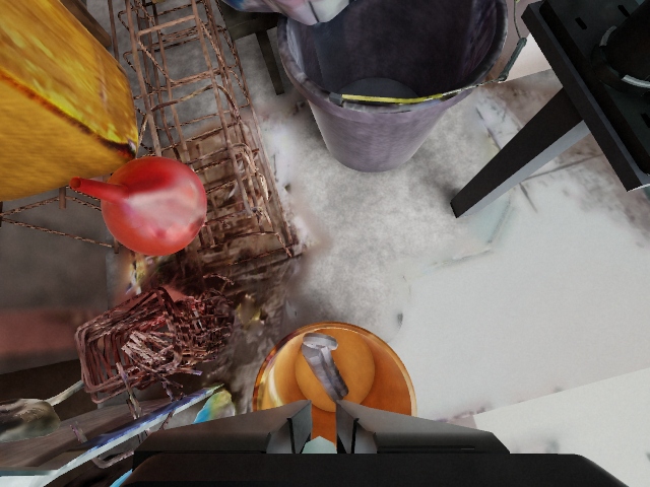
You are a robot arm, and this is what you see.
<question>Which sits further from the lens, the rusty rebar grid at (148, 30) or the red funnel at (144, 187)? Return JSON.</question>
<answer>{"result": "rusty rebar grid"}</answer>
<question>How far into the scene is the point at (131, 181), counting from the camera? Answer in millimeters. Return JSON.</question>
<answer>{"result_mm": 325}</answer>
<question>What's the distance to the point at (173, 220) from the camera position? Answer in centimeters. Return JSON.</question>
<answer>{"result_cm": 34.6}</answer>
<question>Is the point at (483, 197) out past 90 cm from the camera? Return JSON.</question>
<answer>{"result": false}</answer>
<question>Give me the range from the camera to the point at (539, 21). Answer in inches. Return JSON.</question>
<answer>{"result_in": 9.9}</answer>
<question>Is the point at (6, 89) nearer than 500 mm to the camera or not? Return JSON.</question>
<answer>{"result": true}</answer>
